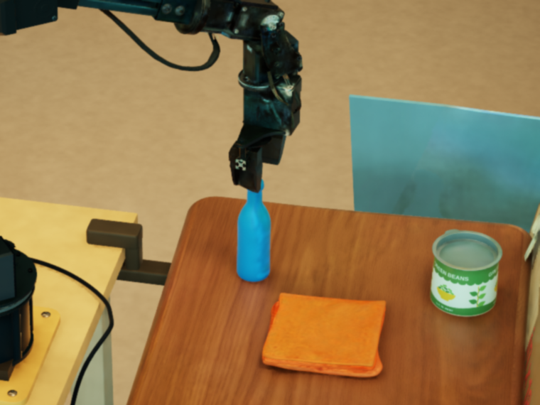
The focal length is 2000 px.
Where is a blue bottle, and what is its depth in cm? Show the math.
Location: (259, 265)
Edge pixels: (237, 230), (270, 230)
Apparent size = 270 - 237 = 33 px
Physical size: about 3.2 cm
Distance from the camera = focal length * physical size / apparent size = 2000 * 3.2 / 33 = 193.9 cm
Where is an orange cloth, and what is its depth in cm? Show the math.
Location: (292, 342)
Edge pixels: (268, 330), (379, 339)
Apparent size = sqrt((379 - 268)^2 + (339 - 330)^2) = 111 px
Physical size: about 10.2 cm
Distance from the camera = focal length * physical size / apparent size = 2000 * 10.2 / 111 = 183.8 cm
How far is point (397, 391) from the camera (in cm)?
179.4
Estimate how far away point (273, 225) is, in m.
2.015
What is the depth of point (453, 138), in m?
2.105
